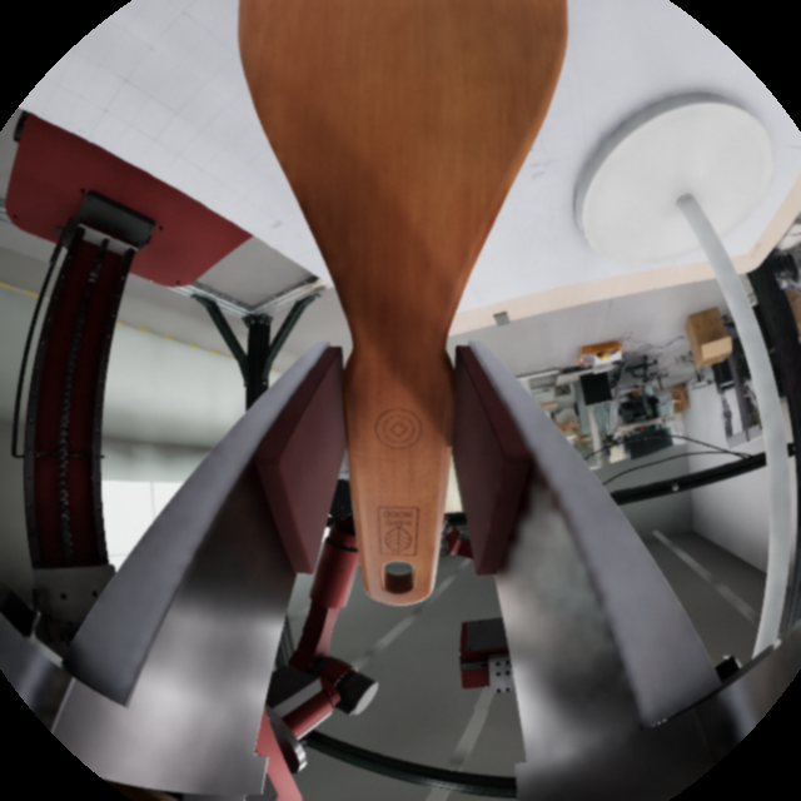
How big is the sideways gap from the hand to the white hook stand at (676, 148), and which way, in millimetres? right by 183 mm
I need the approach-axis distance from the fingertips to the white hook stand at (676, 148). Answer in millimetres. approx. 116 mm
